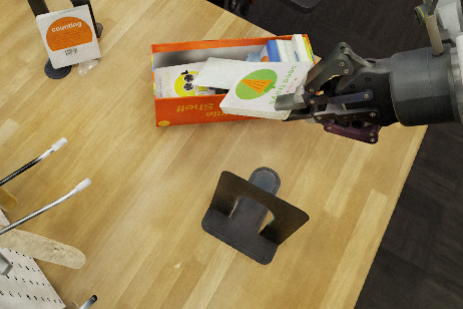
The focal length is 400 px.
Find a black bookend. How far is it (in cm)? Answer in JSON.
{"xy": [251, 207], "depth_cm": 62.4}
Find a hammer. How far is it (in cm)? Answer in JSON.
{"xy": [41, 247], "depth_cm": 38.3}
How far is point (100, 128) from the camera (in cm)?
68.4
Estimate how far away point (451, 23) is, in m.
0.39
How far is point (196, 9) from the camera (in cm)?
81.5
